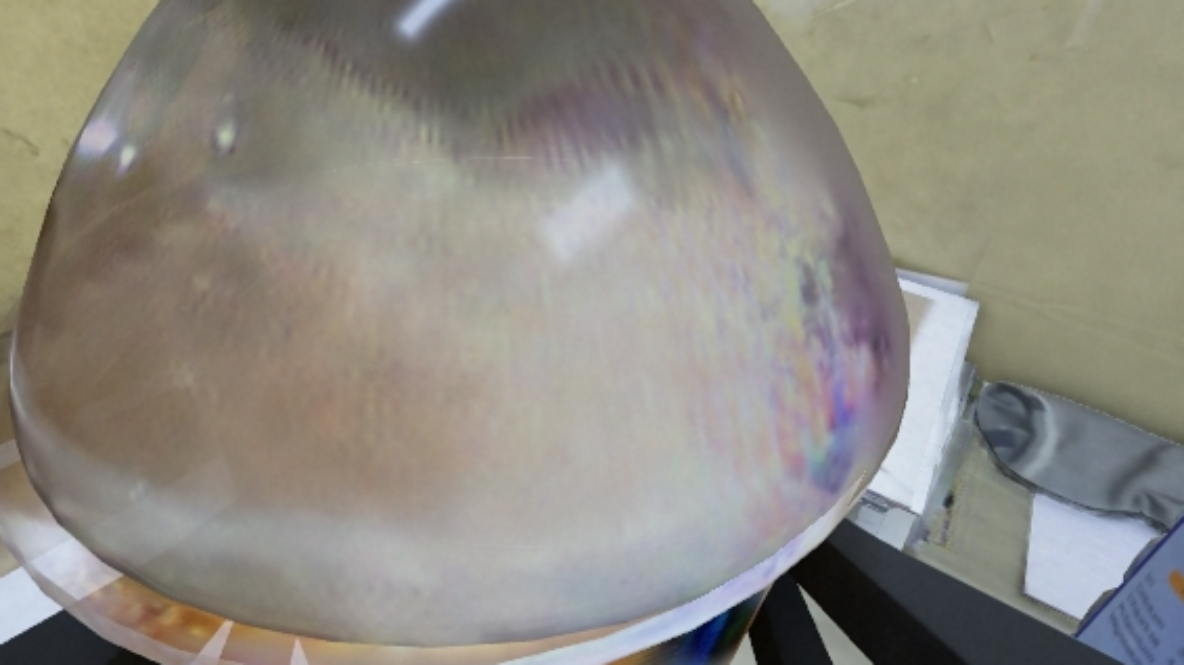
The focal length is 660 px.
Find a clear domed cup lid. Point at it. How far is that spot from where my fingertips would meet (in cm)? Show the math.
Where the fingertips would meet: at (519, 486), depth ≈ 11.8 cm
Clear domed cup lid: at (375, 463), depth ≈ 3.6 cm
Ahead = object depth − fingertip depth = 3.6 − 11.8 = -8.2 cm
Right of the fingertips ≈ -0.9 cm
Down from the fingertips ≈ -2.1 cm
Straight-line distance = √(ahead² + right² + down²) = √((-8.2)² + (-0.9)² + (-2.1)²) = 8.5 cm
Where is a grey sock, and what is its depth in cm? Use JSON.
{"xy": [1049, 459], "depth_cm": 35.8}
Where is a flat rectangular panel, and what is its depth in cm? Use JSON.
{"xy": [919, 488], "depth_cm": 28.6}
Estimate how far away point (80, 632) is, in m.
0.07
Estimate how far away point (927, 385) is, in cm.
34.2
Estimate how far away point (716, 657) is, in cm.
7.5
